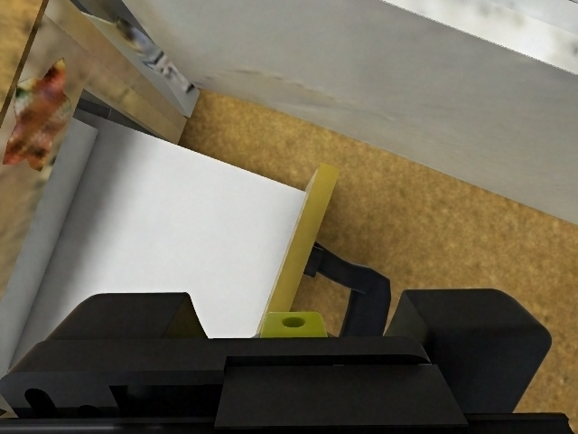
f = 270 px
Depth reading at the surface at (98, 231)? Approximately 27.2 cm
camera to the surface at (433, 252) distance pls Approximately 38.5 cm
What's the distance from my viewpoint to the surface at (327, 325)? Approximately 38.7 cm
